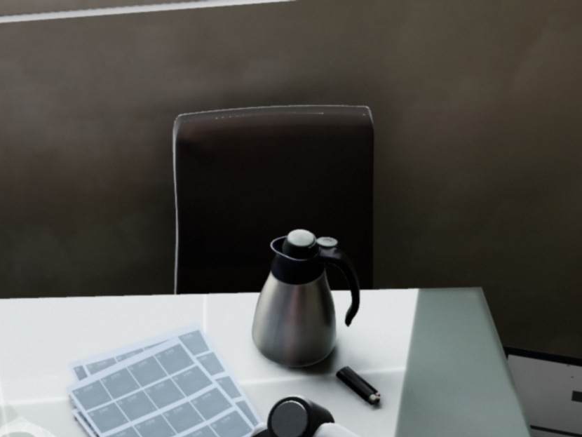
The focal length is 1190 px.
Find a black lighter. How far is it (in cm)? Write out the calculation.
Pixel: (361, 390)
Endpoints: (339, 369), (378, 402)
Apparent span = √((378 − 339)² + (402 − 369)²) = 51 px
Physical span ≈ 8.0 cm
Depth = focal length × physical span / apparent span = 1190 × 8.0 / 51 = 186.7 cm
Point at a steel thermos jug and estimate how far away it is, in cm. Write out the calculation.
Pixel: (306, 328)
Endpoints: (259, 295), (353, 317)
Apparent span = √((353 − 259)² + (317 − 295)²) = 97 px
Physical span ≈ 15.1 cm
Depth = focal length × physical span / apparent span = 1190 × 15.1 / 97 = 185.2 cm
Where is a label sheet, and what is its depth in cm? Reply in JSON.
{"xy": [182, 431], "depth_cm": 176.6}
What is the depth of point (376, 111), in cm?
220.7
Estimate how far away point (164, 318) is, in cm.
195.8
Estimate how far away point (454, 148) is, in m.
2.281
